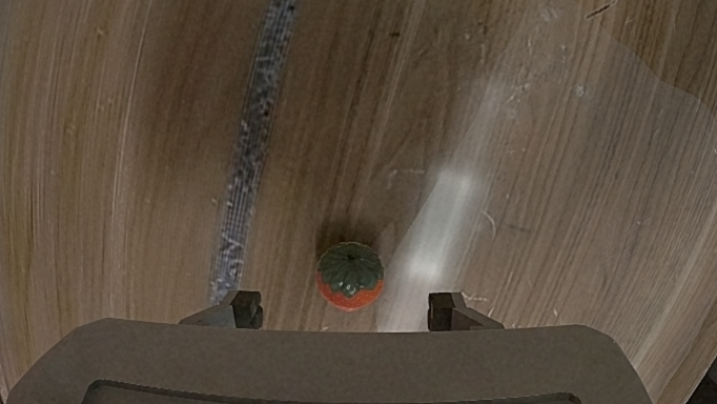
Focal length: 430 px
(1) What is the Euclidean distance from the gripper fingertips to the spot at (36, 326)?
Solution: 338 millimetres
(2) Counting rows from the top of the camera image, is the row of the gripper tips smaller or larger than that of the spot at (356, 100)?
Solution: Larger
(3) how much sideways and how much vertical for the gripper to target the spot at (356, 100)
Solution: Right: 3 millimetres; up: 89 millimetres
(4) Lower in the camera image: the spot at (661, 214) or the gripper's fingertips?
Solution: The gripper's fingertips
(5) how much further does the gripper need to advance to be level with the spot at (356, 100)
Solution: 92 millimetres
